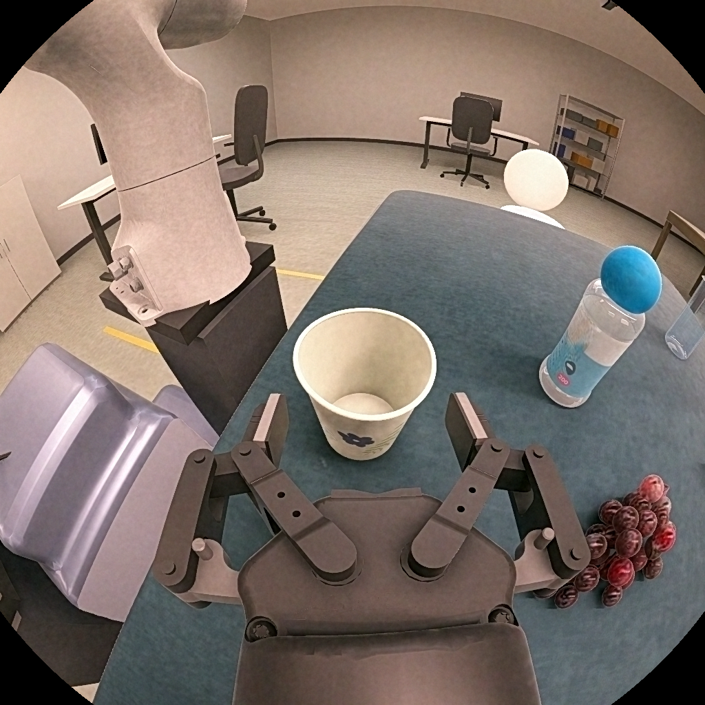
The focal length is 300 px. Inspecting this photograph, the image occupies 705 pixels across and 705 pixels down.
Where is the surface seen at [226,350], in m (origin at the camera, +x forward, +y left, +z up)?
(0.326, 0.145, 0.003)

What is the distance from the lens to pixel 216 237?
269 mm

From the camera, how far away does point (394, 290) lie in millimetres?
329

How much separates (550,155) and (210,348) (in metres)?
1.83

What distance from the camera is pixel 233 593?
6.3 cm

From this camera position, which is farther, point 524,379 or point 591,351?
point 524,379

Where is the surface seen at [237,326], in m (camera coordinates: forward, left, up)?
(0.333, 0.134, 0.030)

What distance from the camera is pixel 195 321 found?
0.28 meters

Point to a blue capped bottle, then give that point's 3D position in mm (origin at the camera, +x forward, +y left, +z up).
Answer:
(575,357), at (192, -176, -4)

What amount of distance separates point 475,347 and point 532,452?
17.9 cm

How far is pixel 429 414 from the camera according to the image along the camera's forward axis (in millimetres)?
224

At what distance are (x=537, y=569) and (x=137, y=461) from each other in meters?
0.34

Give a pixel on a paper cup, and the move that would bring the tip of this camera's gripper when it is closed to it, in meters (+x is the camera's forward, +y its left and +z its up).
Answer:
[360, 385], offset (0.067, 0.002, 0.001)

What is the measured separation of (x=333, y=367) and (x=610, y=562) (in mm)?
249

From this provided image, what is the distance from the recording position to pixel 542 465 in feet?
0.32

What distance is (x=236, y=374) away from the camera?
14.08 inches

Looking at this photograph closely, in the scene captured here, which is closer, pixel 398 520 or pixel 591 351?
pixel 398 520

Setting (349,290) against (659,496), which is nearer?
(659,496)

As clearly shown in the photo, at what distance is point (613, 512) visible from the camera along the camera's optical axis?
130mm
